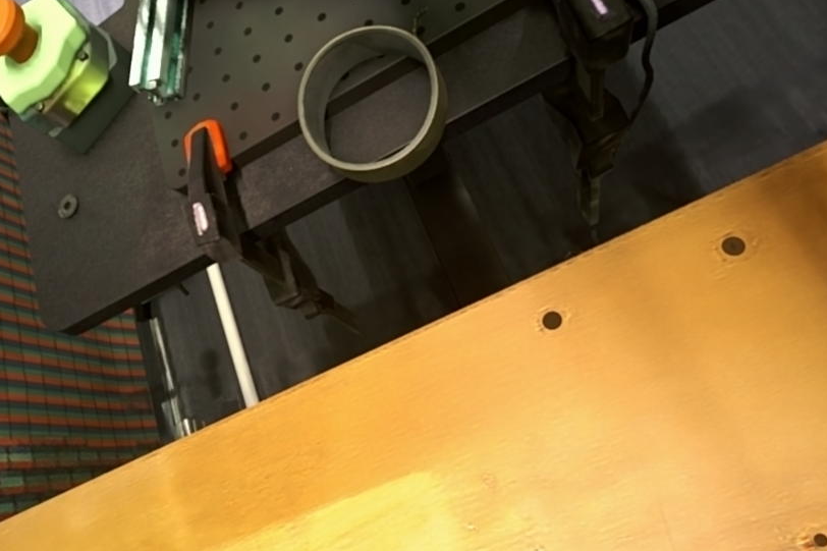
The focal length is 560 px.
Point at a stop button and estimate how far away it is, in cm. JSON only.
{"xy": [65, 75], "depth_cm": 39.2}
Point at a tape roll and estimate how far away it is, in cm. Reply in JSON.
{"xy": [315, 93], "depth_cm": 33.2}
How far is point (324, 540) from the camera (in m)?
0.286
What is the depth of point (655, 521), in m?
0.232
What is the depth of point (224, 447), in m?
0.320
